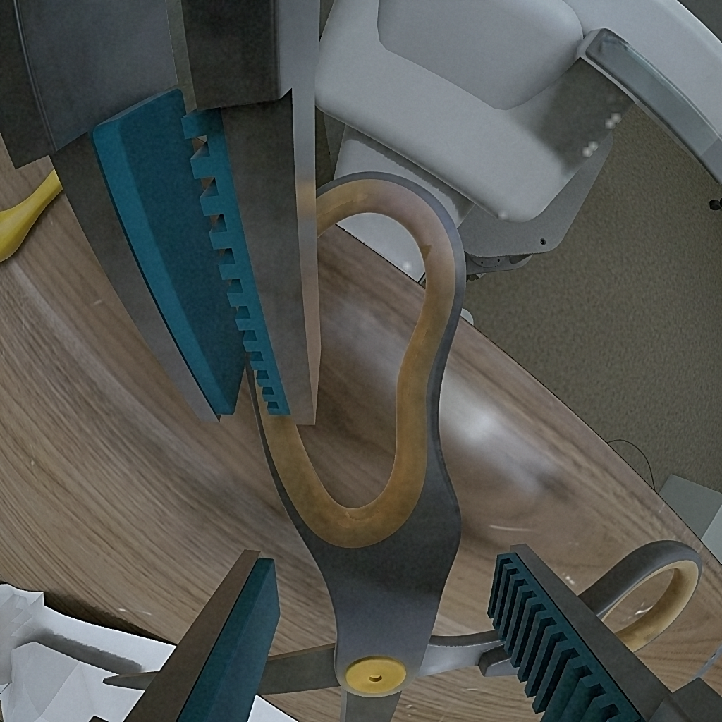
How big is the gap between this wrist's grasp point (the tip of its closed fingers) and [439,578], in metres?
0.011

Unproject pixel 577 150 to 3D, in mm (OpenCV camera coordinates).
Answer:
(202, -197, 268)

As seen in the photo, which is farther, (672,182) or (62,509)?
(672,182)

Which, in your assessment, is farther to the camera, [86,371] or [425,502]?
[86,371]

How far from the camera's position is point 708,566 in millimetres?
143

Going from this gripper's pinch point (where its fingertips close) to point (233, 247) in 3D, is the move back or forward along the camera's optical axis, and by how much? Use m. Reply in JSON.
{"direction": "back", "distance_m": 0.031}

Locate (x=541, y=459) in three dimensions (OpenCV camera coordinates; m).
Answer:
(0.076, 0.042, 0.141)

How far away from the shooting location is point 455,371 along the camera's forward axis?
140 mm

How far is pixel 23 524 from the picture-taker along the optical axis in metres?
0.141

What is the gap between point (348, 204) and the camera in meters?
0.065

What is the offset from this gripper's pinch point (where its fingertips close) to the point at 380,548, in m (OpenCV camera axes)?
(-0.002, -0.012, -0.003)

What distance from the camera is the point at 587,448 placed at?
0.141m

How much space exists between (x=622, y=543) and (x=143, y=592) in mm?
247

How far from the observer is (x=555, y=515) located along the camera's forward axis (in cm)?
14.1

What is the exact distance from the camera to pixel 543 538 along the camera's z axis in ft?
0.464

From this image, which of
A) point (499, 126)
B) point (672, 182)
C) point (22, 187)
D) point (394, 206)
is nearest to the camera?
point (394, 206)

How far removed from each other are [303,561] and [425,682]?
0.338 feet

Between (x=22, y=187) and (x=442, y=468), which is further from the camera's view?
(x=22, y=187)

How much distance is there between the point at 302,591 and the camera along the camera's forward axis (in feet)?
0.464

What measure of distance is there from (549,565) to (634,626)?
0.067 meters

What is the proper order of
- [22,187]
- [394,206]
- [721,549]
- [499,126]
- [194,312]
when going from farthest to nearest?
[721,549], [499,126], [22,187], [394,206], [194,312]

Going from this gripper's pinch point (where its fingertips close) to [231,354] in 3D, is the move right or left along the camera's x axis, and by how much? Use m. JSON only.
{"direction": "left", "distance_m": 0.027}

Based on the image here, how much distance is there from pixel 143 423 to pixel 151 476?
0.024 meters

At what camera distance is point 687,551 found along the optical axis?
6.8 cm

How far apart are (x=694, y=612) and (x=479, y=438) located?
9.54 inches

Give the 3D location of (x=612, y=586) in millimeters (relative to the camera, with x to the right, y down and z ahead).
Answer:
(67, 60, 70)

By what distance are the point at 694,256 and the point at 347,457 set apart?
1641 millimetres
